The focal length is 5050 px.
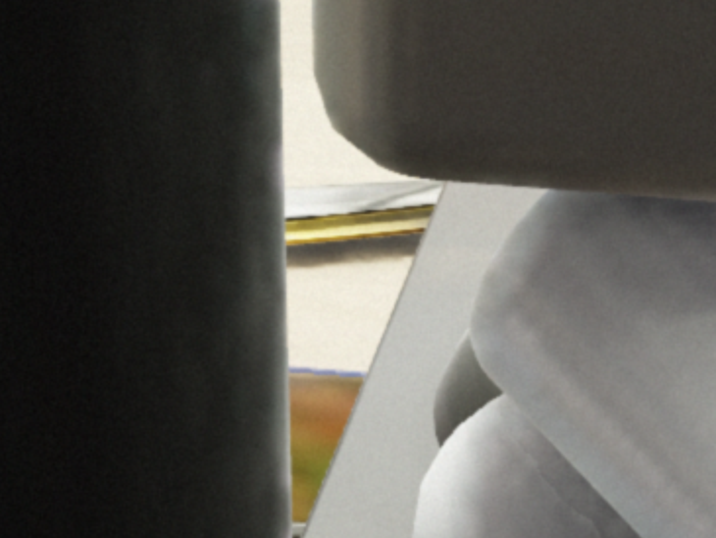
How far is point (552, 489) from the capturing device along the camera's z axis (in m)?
0.50

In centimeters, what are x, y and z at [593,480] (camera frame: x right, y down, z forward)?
(2.1, 1.9, 46.0)

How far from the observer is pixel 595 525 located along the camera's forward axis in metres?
0.50

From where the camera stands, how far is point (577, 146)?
44.4 cm

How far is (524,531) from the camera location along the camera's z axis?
503 millimetres

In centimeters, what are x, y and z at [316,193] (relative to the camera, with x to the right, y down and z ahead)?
(-0.7, -1.3, 85.5)

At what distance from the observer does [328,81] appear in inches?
17.73

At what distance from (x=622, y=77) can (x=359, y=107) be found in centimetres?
2.4

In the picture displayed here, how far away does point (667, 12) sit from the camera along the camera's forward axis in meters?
0.44

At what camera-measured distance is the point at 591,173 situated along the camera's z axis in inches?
17.55

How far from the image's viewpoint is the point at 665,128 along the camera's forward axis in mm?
441

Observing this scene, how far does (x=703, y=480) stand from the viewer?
0.45 m

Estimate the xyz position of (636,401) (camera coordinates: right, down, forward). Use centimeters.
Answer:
(2.5, 1.2, 45.0)
